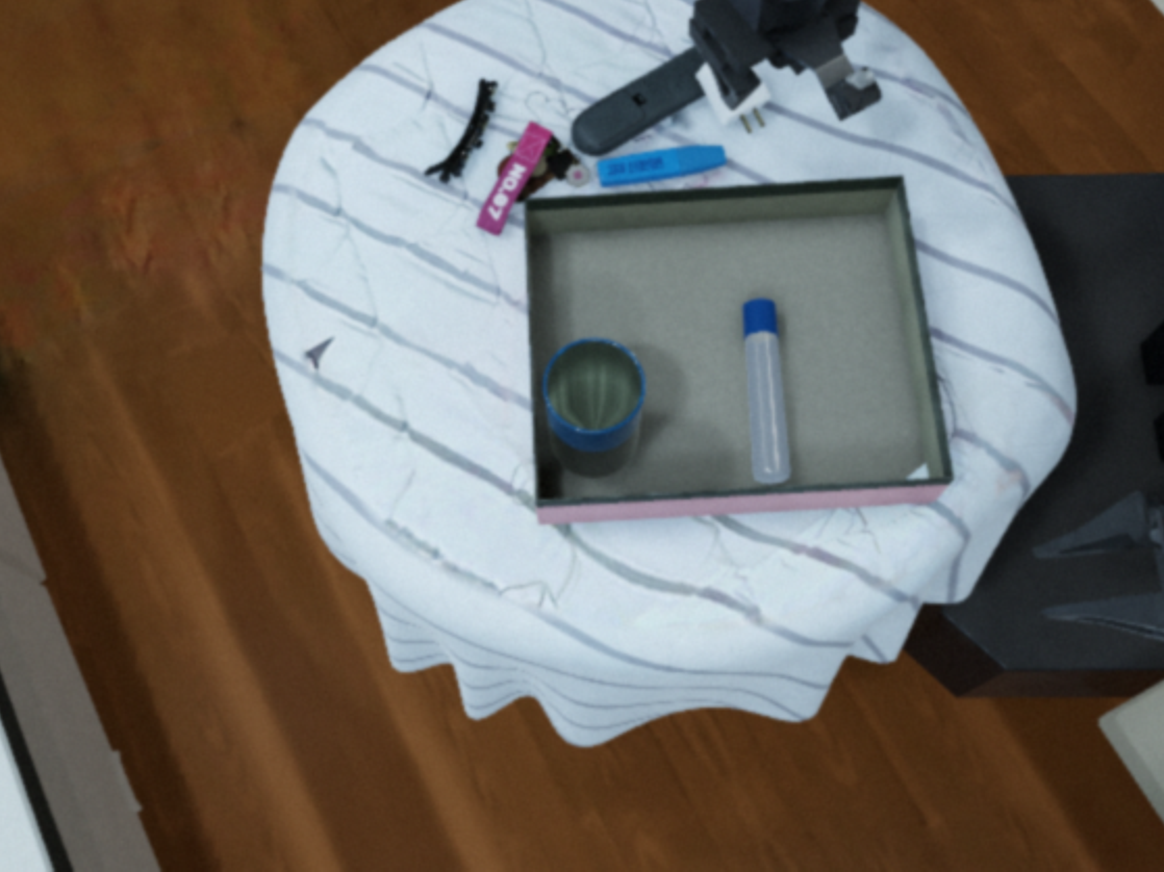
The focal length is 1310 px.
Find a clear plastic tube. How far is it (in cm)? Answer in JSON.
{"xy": [756, 352], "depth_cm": 97.0}
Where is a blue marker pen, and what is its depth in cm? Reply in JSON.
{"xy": [669, 169], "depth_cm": 104.4}
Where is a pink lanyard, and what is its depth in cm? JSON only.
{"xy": [525, 175], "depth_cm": 103.6}
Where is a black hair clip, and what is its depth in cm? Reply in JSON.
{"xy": [454, 159], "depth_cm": 105.7}
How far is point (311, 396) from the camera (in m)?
1.003
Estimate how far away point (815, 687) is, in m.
1.072
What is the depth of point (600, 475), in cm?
95.0
